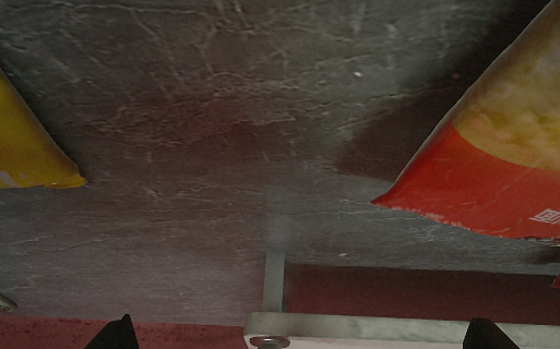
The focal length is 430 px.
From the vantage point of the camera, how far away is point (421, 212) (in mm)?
180

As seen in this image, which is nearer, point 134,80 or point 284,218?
point 134,80

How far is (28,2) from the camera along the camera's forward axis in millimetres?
151

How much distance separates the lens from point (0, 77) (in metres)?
0.17

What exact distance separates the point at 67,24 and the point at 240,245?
0.21 metres

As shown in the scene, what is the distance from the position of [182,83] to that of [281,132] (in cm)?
5.2

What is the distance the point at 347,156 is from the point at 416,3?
0.09 metres

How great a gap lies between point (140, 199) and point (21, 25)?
137 millimetres

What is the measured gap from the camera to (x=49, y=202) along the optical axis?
28.9cm

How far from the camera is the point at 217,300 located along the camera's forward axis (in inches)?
18.89

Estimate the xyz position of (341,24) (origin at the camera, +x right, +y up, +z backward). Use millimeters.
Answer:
(21, 52, -150)

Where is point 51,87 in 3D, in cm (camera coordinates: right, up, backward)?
(-9.8, 3.7, -18.9)

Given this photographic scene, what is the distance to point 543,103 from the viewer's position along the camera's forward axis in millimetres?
119

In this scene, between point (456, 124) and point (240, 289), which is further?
point (240, 289)

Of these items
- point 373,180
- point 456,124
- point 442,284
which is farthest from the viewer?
point 442,284

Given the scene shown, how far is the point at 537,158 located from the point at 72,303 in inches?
20.93

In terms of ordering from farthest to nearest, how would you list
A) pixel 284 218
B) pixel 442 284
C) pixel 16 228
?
pixel 442 284 → pixel 16 228 → pixel 284 218

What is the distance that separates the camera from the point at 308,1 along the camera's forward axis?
142 millimetres

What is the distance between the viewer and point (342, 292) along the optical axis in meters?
0.43

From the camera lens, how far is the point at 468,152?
0.14 meters

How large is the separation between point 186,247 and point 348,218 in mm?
137

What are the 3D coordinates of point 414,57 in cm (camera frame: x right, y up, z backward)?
(5.1, 4.4, -16.0)

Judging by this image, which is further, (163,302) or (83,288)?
(163,302)
